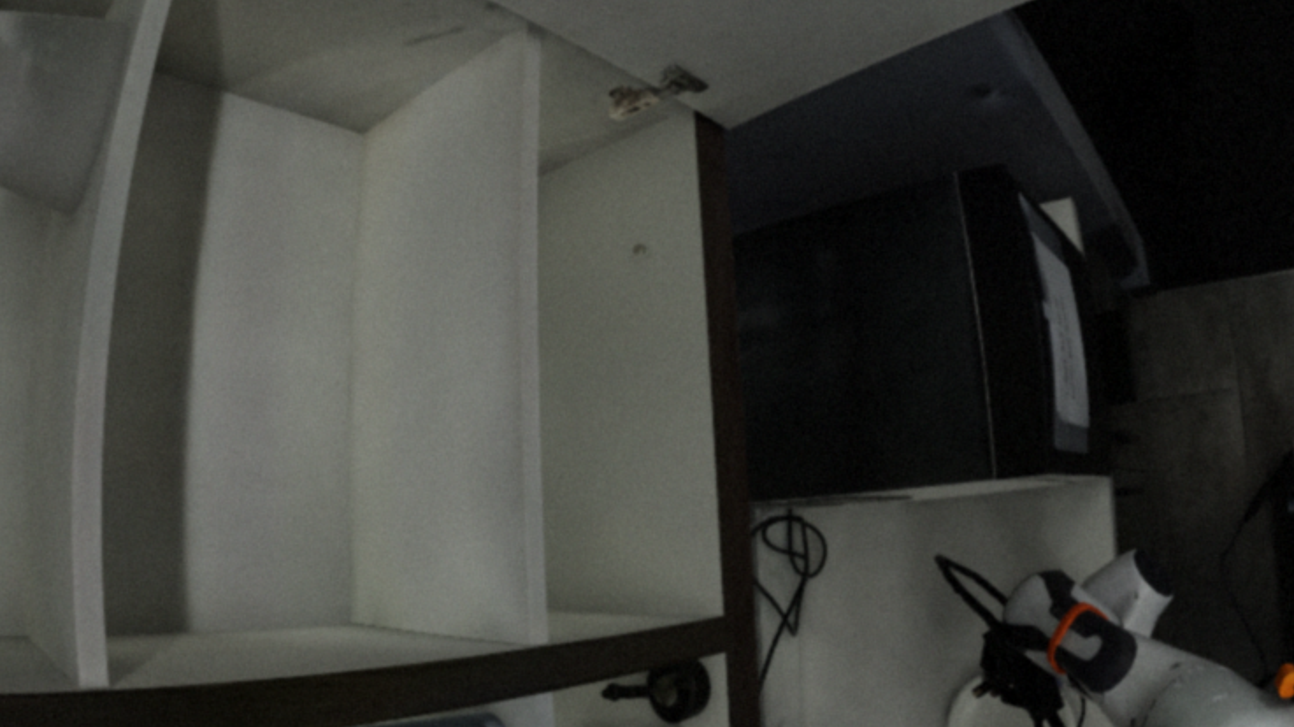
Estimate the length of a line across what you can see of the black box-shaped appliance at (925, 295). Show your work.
Actual size ≈ 38.5 cm
Endpoints: (913, 182), (948, 496)
Size in the image = √((948 - 913)² + (496 - 182)²) = 316 px
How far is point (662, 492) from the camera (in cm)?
89.1
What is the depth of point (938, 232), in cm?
94.1
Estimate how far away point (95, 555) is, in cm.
38.3
